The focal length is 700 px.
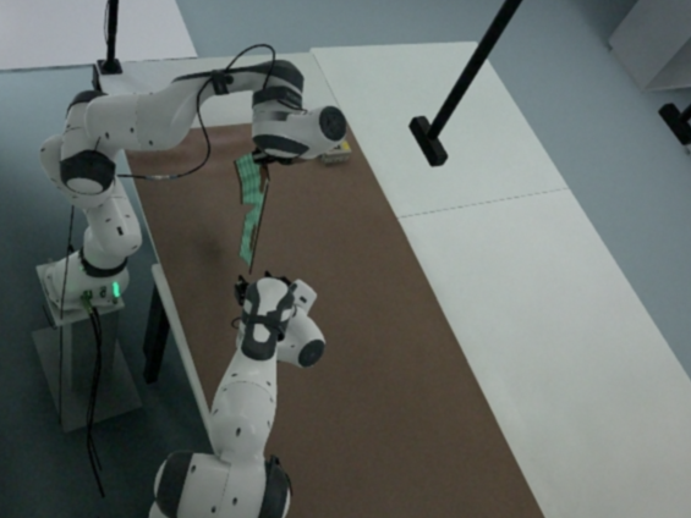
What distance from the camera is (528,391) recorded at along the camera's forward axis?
2.130 m

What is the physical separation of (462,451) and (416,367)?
272 mm

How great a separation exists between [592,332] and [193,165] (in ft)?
4.665

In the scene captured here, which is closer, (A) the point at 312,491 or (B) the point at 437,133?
(B) the point at 437,133

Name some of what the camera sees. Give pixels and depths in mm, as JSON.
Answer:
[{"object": "folded checked cloth", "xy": [250, 191], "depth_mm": 1901}]

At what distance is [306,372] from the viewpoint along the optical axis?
1.929m

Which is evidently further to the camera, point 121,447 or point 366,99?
point 366,99

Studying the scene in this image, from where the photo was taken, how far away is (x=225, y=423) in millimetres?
1123

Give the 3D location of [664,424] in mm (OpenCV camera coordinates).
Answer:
(1025, 532, 2227)

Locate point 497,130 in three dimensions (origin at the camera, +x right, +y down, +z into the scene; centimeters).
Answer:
(59.7, -50.7, 275.2)

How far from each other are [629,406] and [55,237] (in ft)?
7.166

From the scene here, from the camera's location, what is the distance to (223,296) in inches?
77.76

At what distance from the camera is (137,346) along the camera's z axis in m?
2.609

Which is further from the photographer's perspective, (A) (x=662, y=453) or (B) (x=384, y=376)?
(A) (x=662, y=453)

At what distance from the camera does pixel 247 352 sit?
1.246m

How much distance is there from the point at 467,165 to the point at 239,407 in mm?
1683

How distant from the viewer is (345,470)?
181.1 cm

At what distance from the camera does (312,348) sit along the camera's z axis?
1.442 metres
